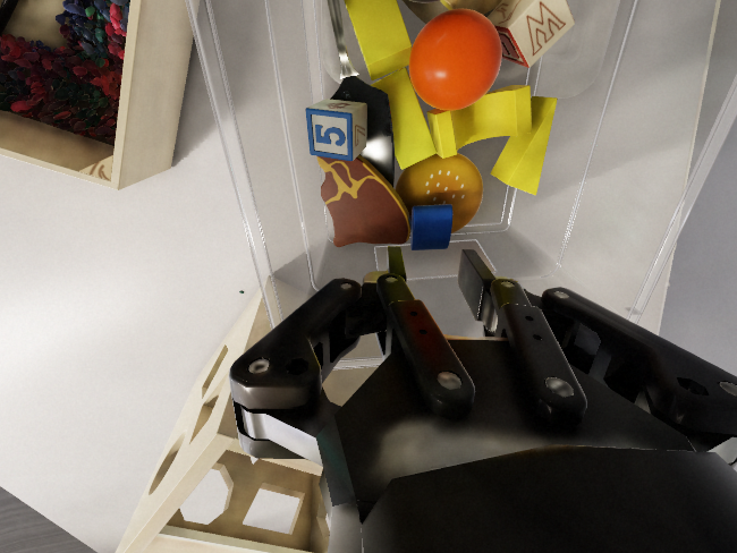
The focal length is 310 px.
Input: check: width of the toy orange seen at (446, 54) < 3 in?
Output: Yes.
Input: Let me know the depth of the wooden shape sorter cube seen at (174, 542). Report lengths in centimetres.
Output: 19.0 cm.
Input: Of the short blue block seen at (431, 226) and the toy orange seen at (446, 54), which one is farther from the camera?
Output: The short blue block.
